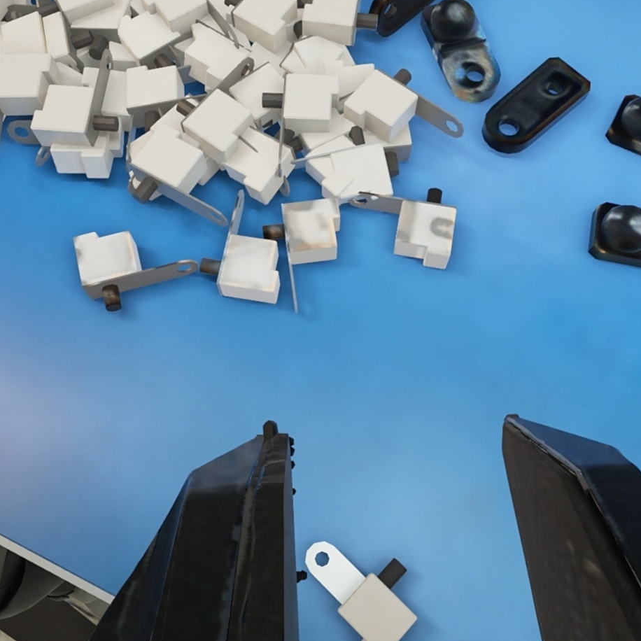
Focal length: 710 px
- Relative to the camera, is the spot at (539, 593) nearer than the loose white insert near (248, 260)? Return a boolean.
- True
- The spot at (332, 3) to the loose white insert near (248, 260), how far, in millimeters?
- 99 millimeters
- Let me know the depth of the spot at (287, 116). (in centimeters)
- 23.5 centimeters
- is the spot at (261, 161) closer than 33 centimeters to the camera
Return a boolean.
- True
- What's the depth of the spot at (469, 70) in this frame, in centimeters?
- 26.3 centimeters
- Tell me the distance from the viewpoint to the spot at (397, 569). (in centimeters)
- 19.7 centimeters
